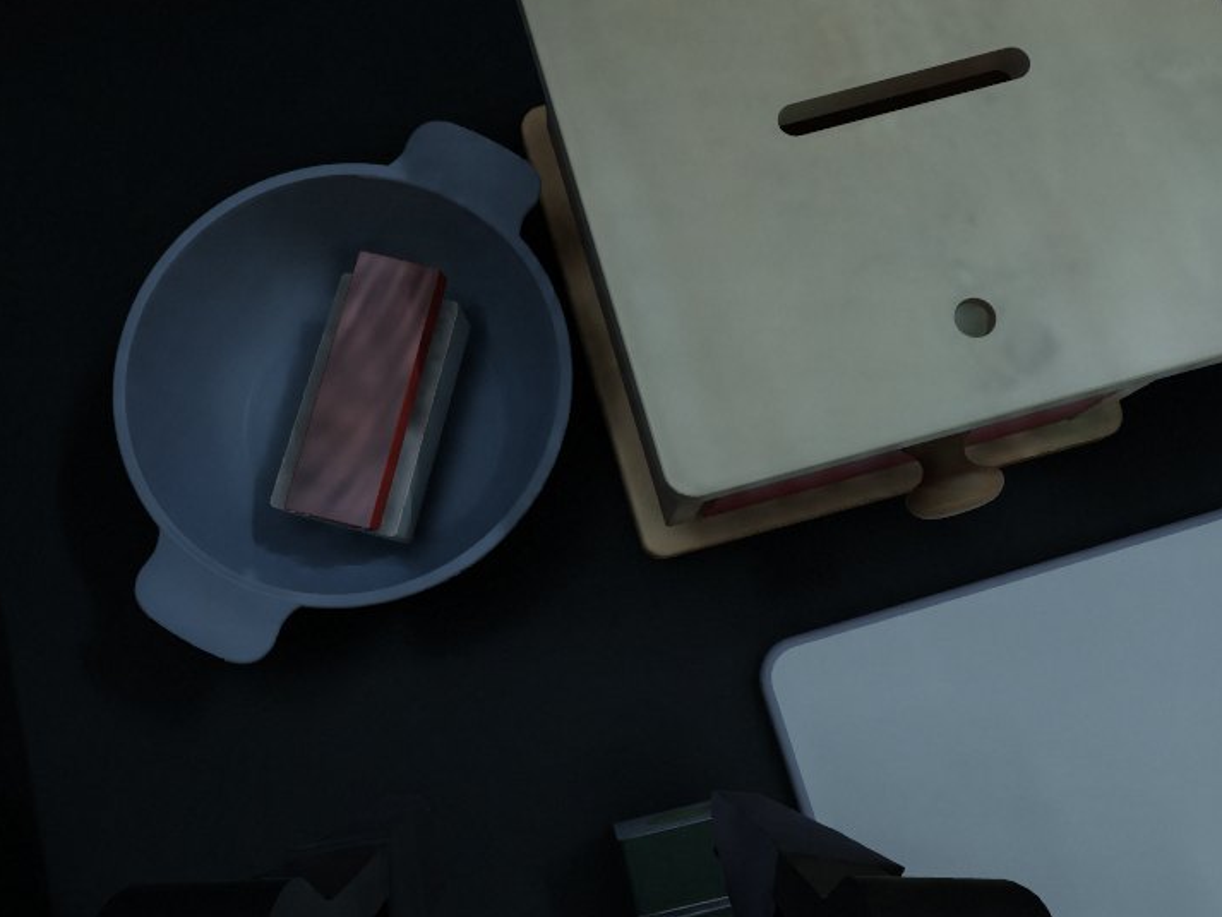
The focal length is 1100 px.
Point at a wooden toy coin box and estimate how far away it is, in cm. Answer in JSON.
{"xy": [746, 69], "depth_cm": 24.3}
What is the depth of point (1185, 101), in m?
0.24
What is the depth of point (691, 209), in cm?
23.8
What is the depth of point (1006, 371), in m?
0.23
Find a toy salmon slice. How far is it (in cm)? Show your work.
Pixel: (379, 415)
Edge pixels: (330, 521), (402, 260)
Size in pixels = √((402 - 330)² + (521 - 260)²) = 271 px
True size ≈ 7.5 cm
Depth = focal length · true size / size in pixels = 1100 · 7.5 / 271 = 30.4 cm
